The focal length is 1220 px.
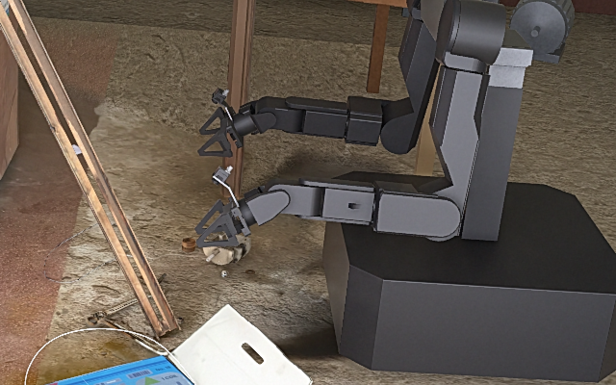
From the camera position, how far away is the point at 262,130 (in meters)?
2.860

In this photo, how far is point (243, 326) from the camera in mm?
2309

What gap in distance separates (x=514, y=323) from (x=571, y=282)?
0.485 feet

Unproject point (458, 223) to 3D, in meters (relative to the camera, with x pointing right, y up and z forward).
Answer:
(0.294, -0.061, 2.385)

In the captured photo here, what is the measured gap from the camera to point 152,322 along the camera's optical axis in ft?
8.637

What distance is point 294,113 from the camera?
112.17 inches

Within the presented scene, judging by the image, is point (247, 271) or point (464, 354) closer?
point (464, 354)

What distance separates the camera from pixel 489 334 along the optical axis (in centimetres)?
250.3

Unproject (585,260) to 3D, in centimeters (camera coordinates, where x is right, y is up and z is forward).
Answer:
(59.9, -14.6, 263.0)

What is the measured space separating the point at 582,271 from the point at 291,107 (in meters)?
0.771

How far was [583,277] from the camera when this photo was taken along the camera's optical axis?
254.6cm

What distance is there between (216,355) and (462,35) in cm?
76.2

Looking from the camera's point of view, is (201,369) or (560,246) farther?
(560,246)

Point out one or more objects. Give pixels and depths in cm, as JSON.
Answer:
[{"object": "long brown channel bar", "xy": [86, 150], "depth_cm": 250.7}, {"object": "silver combination wrench", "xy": [124, 305], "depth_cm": 274.7}]

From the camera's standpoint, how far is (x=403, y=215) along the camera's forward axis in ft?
7.777

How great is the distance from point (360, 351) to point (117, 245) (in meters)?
0.556

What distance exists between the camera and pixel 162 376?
7.460 feet

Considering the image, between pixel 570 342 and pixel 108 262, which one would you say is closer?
pixel 570 342
